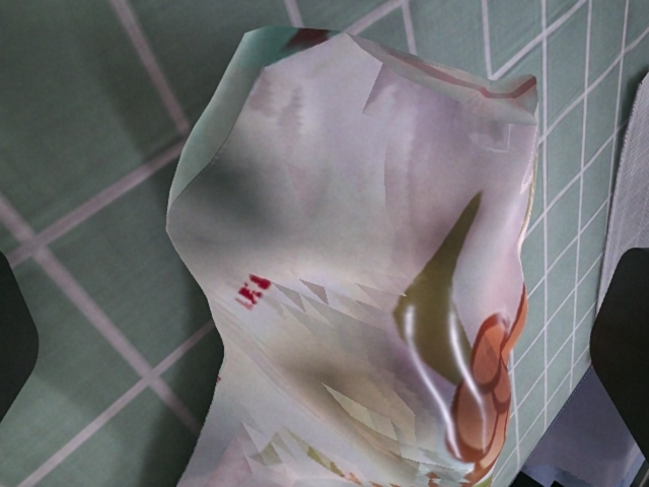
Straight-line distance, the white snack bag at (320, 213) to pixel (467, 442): 5.3 cm.
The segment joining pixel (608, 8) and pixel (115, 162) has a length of 23.9 cm.
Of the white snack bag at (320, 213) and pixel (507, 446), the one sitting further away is pixel (507, 446).
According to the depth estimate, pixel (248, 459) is 12.5 cm from the camera.
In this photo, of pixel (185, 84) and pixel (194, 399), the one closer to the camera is pixel (185, 84).
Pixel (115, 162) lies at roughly 10.7 cm from the camera.
